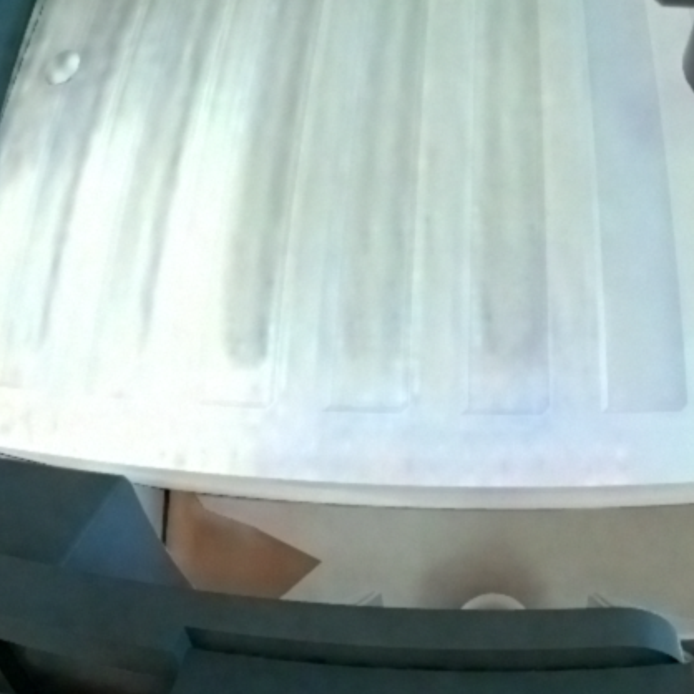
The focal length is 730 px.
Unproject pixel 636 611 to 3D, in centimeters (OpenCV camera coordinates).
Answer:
(1.6, 1.6, 3.9)

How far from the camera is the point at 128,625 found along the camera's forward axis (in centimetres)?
4.1

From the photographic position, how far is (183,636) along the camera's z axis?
4.1 centimetres

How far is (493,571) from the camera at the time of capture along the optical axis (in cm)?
17.3

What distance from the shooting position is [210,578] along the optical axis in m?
0.19

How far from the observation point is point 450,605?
0.567 ft

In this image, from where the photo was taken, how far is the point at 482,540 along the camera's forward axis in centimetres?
17.5

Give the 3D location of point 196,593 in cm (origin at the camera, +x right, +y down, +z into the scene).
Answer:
(-1.0, 1.5, 4.3)

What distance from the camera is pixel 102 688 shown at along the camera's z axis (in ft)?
0.16

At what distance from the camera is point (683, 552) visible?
164 mm

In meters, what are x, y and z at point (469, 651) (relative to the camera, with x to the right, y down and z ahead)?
(0.006, 0.017, 0.038)

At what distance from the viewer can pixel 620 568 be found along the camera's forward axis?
0.546 feet
